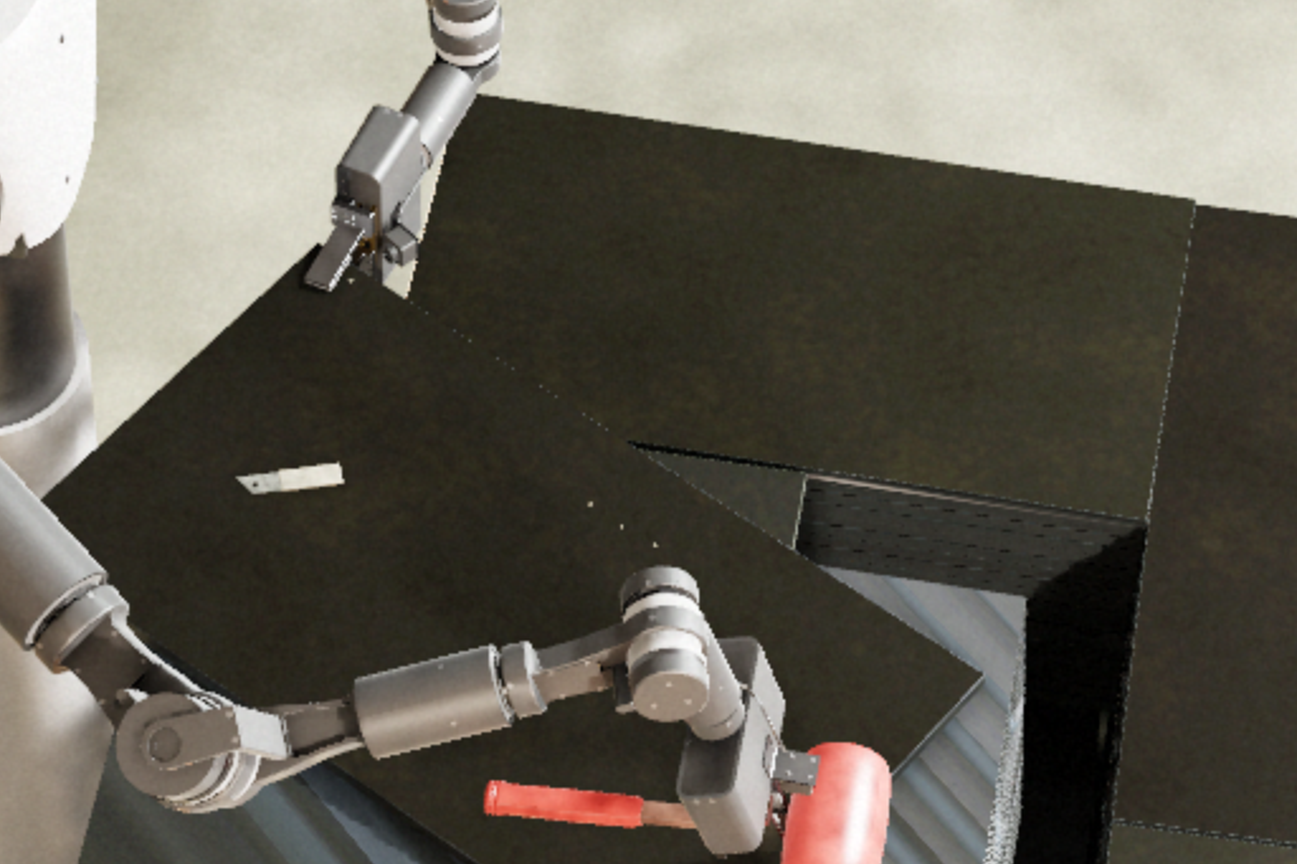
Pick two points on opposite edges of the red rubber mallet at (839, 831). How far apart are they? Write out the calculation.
Real size ≈ 7.8 cm
Edge pixels: (782, 831), (886, 831)
Size in the image = 886 - 782 = 104 px
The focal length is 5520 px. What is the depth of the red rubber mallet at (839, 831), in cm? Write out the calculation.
Depth = focal length × real size / size in the image = 5520 × 7.8 / 104 = 414.0 cm
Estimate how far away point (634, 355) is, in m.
4.950
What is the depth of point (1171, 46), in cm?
597.2
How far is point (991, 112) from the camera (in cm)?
591.4
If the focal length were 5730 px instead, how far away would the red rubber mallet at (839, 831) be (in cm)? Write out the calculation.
Depth = focal length × real size / size in the image = 5730 × 7.8 / 104 = 429.8 cm
